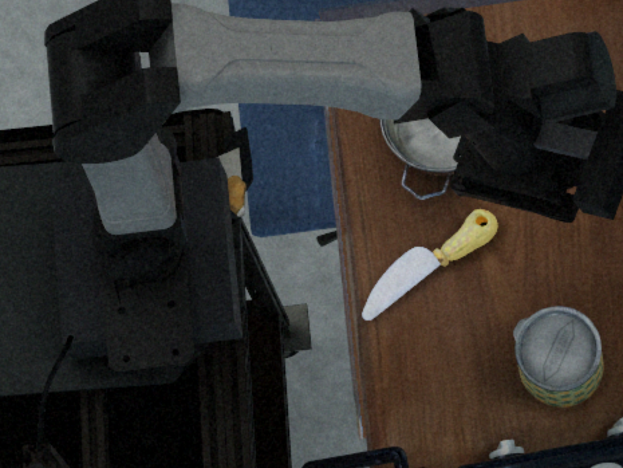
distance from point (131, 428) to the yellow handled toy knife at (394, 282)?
About 0.26 meters
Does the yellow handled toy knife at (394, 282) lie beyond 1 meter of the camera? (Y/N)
Y
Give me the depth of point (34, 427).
About 2.75 meters
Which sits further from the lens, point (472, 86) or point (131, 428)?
Point (131, 428)
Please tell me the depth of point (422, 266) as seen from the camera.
About 2.65 meters
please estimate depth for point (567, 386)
About 2.55 meters
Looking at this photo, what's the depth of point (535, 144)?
About 2.44 meters
